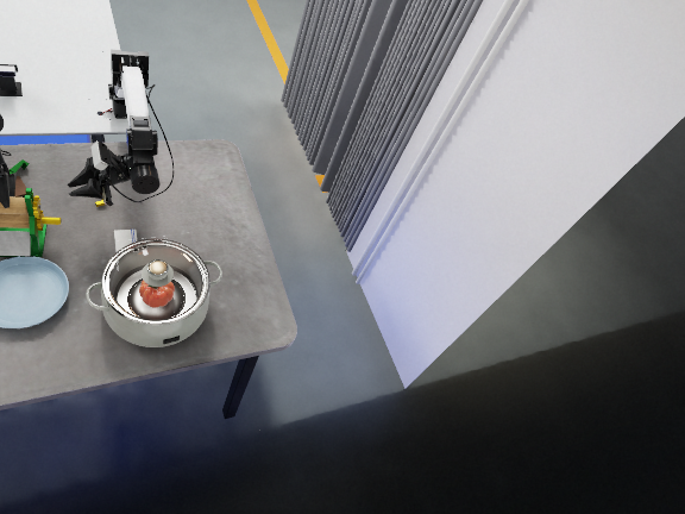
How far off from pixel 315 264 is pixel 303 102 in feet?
3.074

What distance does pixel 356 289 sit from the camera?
8.200ft

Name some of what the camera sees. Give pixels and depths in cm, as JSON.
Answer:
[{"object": "roller", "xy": [18, 206], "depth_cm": 121.6}, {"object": "steamer", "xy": [144, 336], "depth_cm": 119.6}, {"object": "blue plate", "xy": [36, 284], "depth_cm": 126.9}, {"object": "clear lid", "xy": [173, 273], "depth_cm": 121.4}]

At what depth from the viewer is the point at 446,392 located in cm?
232.1

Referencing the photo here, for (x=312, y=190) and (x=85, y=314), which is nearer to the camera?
(x=85, y=314)

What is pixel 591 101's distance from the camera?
1284 mm

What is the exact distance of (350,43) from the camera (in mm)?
2281

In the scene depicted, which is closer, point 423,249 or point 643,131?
point 643,131

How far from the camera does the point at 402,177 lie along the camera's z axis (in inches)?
81.87

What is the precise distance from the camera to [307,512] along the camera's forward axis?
186.5cm

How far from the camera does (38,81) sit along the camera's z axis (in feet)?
5.379

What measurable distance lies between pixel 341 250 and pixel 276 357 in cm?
68.7

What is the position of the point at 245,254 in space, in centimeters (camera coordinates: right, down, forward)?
(-28.0, -0.9, 150.8)

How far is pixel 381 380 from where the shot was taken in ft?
7.409

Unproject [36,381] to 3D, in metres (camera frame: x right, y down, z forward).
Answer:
(-0.672, 0.273, 1.149)

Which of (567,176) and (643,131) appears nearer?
(643,131)

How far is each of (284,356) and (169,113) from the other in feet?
4.939

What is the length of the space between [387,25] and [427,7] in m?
0.264
